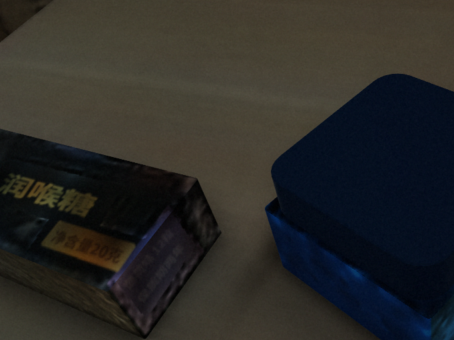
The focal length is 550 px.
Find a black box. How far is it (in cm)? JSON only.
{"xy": [115, 273], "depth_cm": 16.9}
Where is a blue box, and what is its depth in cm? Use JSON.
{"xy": [389, 166], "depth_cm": 15.2}
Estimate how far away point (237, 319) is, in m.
0.185
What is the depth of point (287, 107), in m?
0.257
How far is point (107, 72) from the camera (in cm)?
31.3
